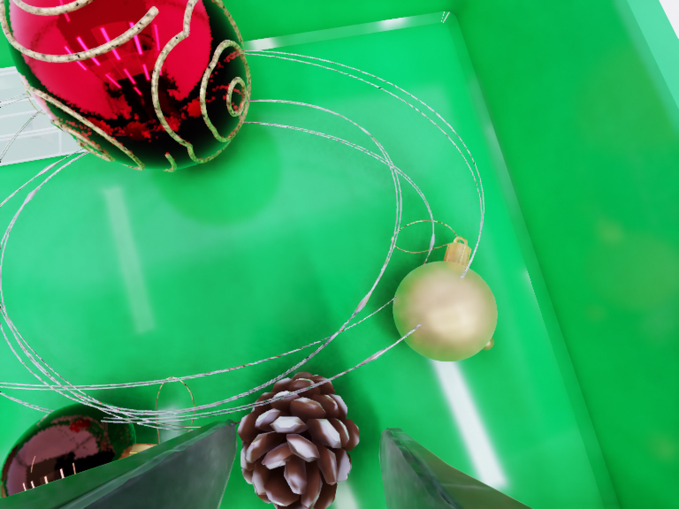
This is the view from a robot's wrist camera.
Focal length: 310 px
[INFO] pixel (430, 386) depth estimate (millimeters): 115
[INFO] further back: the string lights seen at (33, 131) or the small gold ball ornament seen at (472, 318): string lights
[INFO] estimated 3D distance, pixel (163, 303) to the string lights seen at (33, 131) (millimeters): 79
